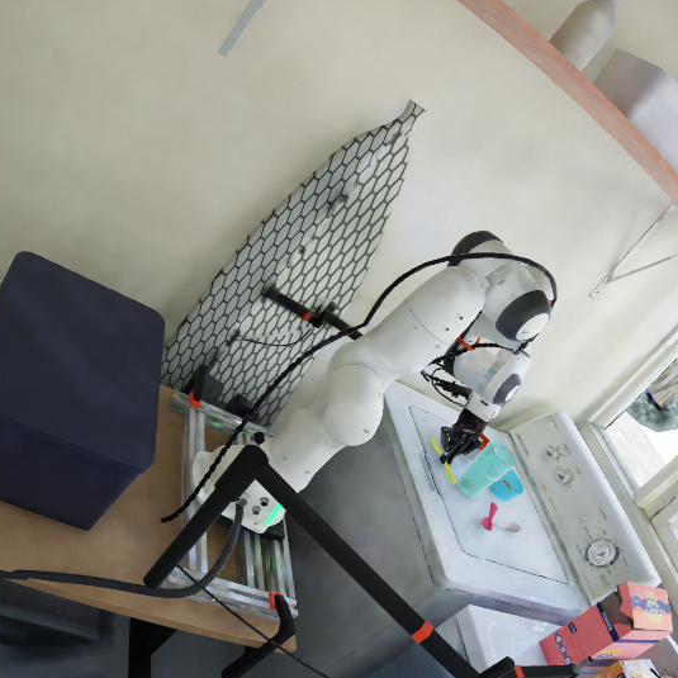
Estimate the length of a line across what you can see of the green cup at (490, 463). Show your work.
Physical size ~ 16.2 cm
Endpoints: (462, 492), (507, 447)
Size in the image = sqrt((507 - 462)**2 + (492 - 447)**2) = 64 px
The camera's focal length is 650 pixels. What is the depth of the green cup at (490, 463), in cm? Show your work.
Depth = focal length * physical size / size in the image = 650 * 16.2 / 64 = 164.5 cm
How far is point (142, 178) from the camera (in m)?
1.403
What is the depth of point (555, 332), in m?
1.888
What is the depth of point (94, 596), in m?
0.999
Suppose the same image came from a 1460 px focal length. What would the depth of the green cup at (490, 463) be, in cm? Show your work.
Depth = focal length * physical size / size in the image = 1460 * 16.2 / 64 = 369.6 cm
